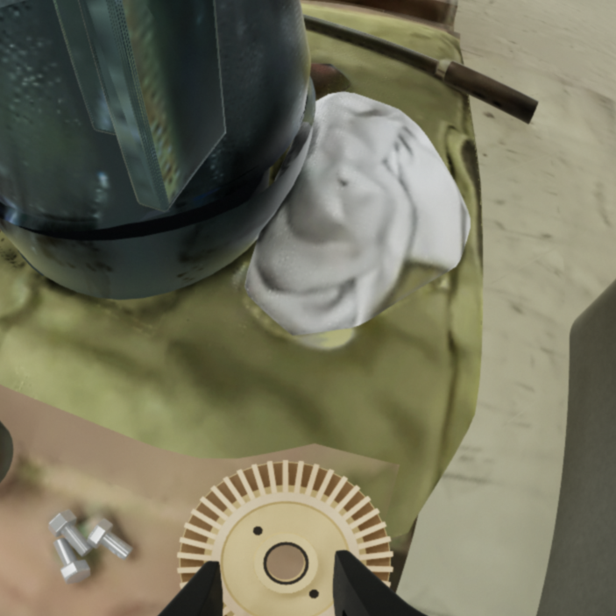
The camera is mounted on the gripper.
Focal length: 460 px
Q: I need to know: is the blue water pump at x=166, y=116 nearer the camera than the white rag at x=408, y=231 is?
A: Yes
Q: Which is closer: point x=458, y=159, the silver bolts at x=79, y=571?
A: silver bolts at x=79, y=571
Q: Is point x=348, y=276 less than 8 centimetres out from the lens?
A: No
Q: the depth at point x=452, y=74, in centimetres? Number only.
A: 23.0
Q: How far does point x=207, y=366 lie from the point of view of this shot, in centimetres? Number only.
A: 14.5
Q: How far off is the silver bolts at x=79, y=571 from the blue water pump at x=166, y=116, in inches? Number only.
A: 4.7
